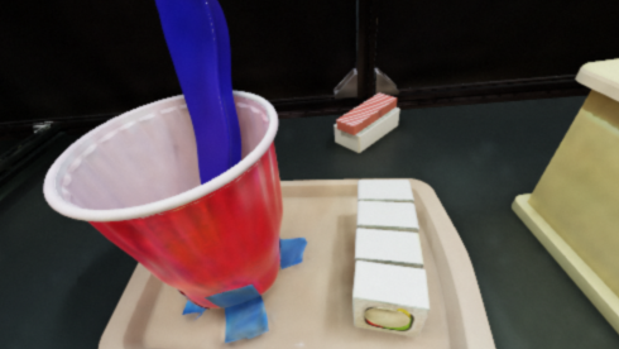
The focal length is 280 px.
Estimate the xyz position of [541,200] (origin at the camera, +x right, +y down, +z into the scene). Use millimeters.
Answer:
(164, 18, 196)

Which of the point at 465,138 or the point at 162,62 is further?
the point at 162,62

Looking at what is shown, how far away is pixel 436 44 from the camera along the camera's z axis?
1.076ft

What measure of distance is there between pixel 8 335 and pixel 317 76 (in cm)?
35.8

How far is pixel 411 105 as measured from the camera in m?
0.35

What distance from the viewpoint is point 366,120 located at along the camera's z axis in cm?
28.4

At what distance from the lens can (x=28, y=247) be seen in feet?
0.79

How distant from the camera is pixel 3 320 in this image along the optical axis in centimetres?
19.0

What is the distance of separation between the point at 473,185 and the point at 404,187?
9.1 cm

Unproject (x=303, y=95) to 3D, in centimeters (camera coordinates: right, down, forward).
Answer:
(-0.8, -10.7, 37.9)

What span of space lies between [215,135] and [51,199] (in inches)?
2.79

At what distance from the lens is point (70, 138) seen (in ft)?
1.30

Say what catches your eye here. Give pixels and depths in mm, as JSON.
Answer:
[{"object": "red striped slab", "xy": [351, 123], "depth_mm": 278}, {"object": "rice block", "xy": [350, 143], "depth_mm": 295}, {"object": "white sushi roll", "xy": [389, 190], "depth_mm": 192}, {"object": "red cup", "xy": [108, 172], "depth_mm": 145}, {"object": "white sushi slice", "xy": [401, 221], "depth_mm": 170}]

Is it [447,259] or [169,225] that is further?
[447,259]

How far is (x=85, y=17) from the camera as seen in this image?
0.32m

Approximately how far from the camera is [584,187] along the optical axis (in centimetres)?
16.4

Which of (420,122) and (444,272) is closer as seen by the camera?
(444,272)

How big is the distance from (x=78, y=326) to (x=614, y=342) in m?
0.31
